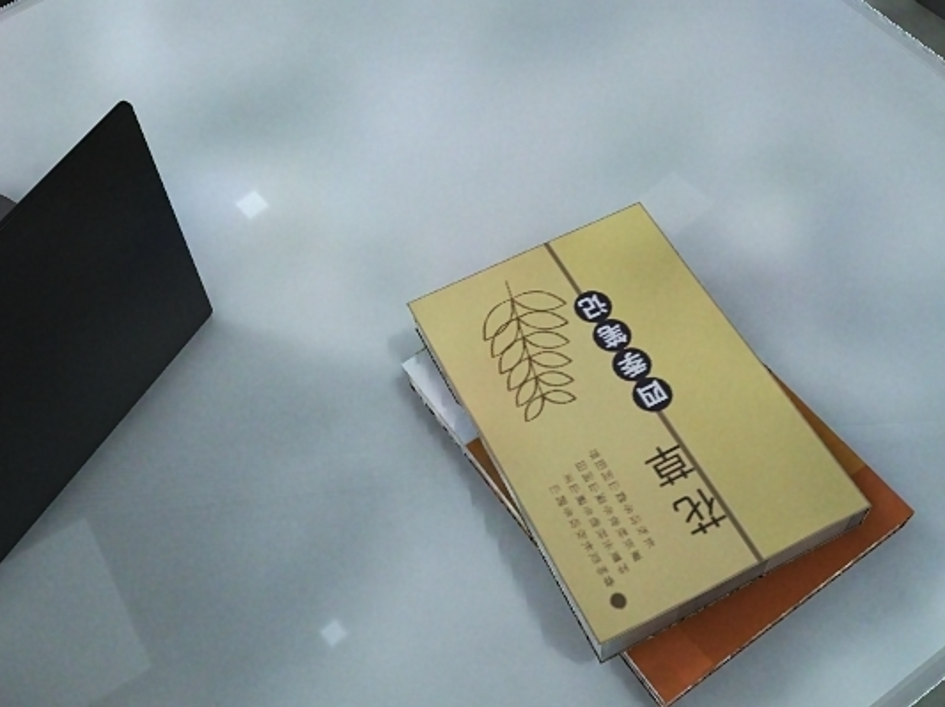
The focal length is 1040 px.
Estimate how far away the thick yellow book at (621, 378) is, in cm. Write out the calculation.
Actual span ≈ 20.5 cm
Edges: (546, 242), (738, 589)
Span in the image = √((738 − 546)² + (589 − 242)²) = 397 px
Distance = focal length × actual span ÷ span in the image = 1040 × 20.5 ÷ 397 = 53.7 cm
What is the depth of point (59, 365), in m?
0.508
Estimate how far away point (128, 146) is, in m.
0.463
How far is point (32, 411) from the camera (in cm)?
50.8
